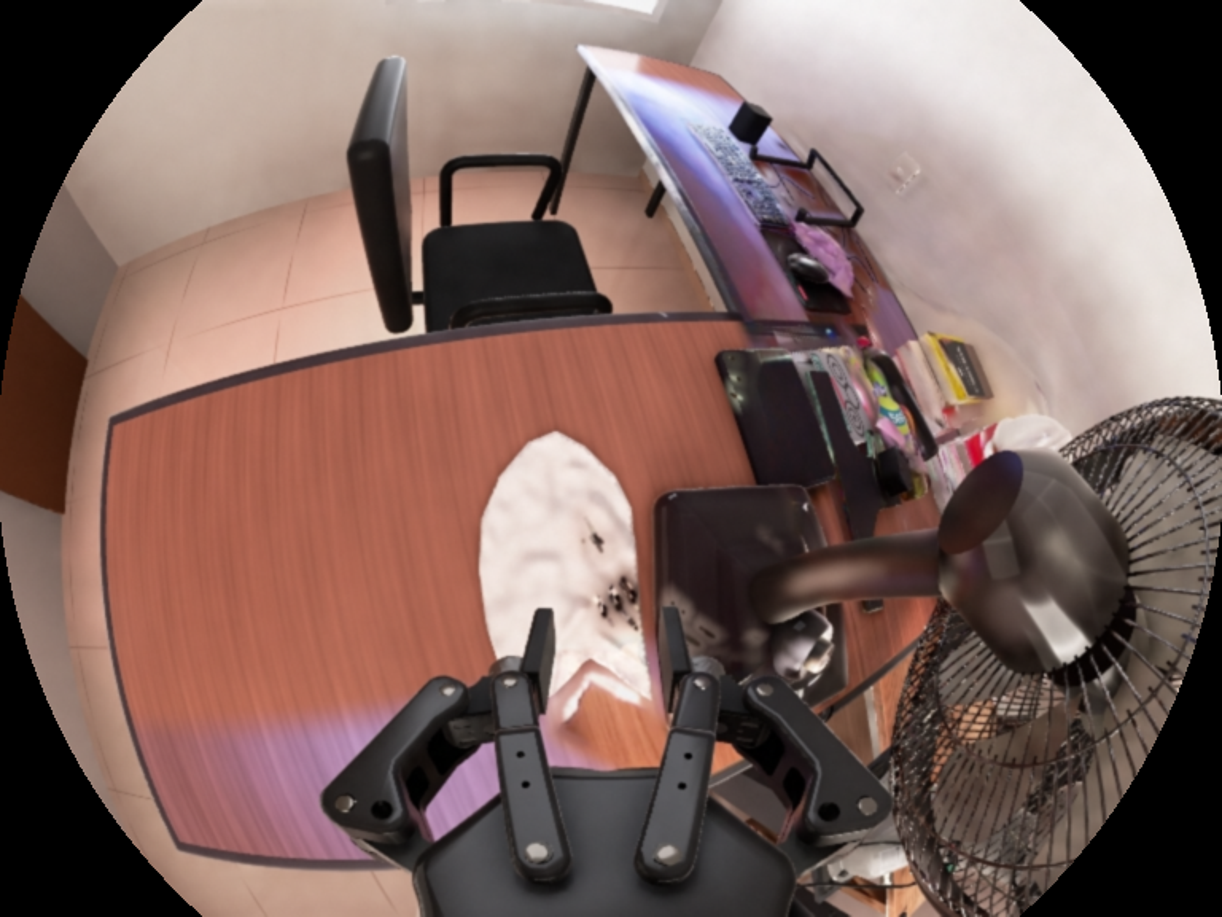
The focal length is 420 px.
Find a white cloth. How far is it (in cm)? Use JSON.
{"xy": [541, 505], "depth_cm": 51.1}
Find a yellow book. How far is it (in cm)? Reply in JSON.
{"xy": [949, 392], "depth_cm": 72.0}
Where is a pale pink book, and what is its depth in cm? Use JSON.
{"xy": [945, 416], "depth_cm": 71.4}
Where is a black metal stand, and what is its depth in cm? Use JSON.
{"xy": [801, 210], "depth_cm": 87.5}
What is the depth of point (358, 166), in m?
0.431
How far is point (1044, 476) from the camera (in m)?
0.149
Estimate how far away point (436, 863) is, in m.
0.055
